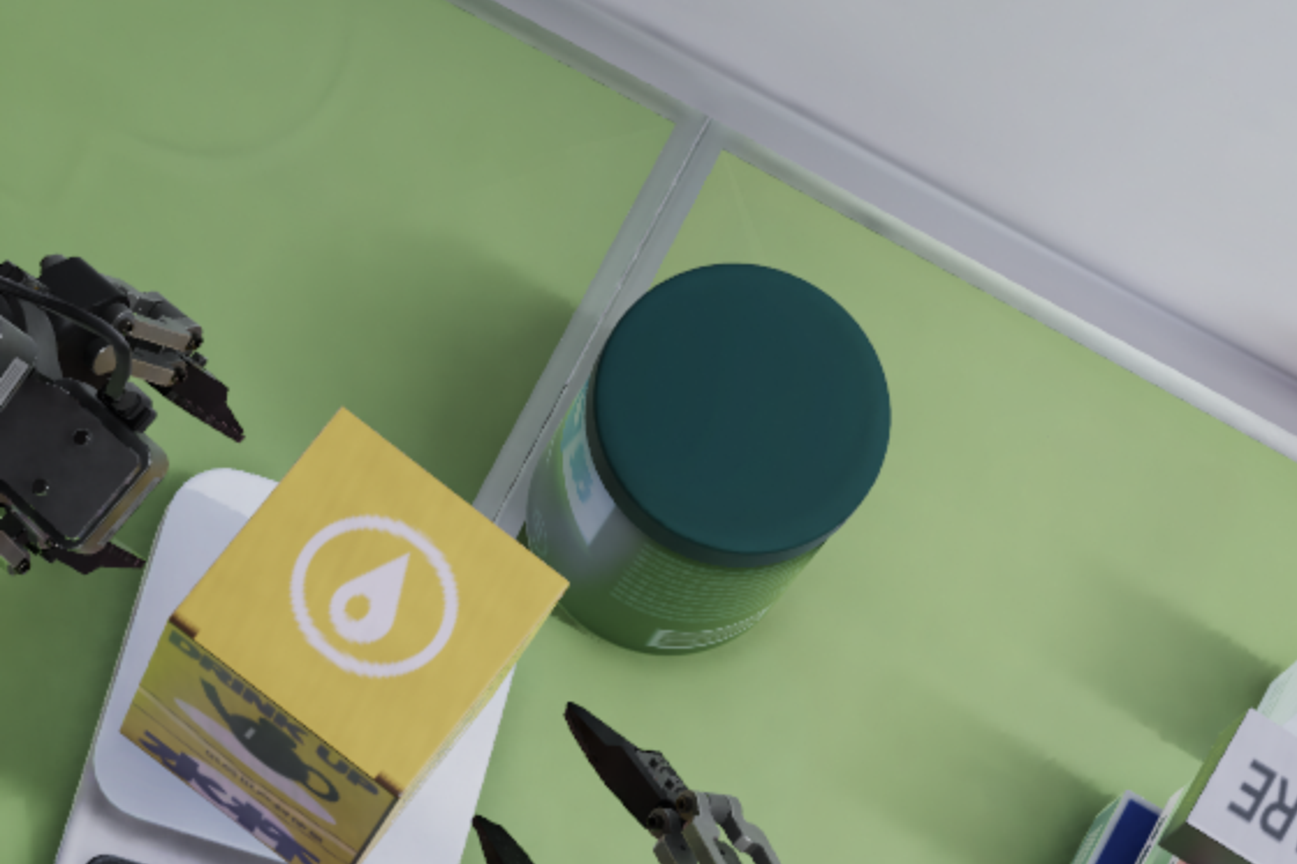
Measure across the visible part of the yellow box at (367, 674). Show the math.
Real size ≈ 9.9 cm
Endpoints: (217, 558), (456, 744)
Size in the image = √((456 − 217)² + (744 − 558)²) = 303 px
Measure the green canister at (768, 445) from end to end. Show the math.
Real size ≈ 10.5 cm
Endpoints: (630, 307), (845, 522)
Size in the image = √((845 − 630)² + (522 − 307)²) = 304 px
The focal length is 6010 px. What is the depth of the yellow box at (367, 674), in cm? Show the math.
Distance from the camera = focal length × real size / size in the image = 6010 × 9.9 / 303 = 196.4 cm
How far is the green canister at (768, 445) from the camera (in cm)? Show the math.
Distance from the camera = focal length × real size / size in the image = 6010 × 10.5 / 304 = 207.6 cm
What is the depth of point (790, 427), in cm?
207.1
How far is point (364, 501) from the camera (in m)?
1.987
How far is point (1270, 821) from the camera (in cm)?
206.3
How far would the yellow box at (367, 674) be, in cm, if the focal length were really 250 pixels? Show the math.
Distance from the camera = focal length × real size / size in the image = 250 × 9.9 / 303 = 8.2 cm
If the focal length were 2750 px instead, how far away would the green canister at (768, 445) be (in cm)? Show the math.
Distance from the camera = focal length × real size / size in the image = 2750 × 10.5 / 304 = 95.0 cm
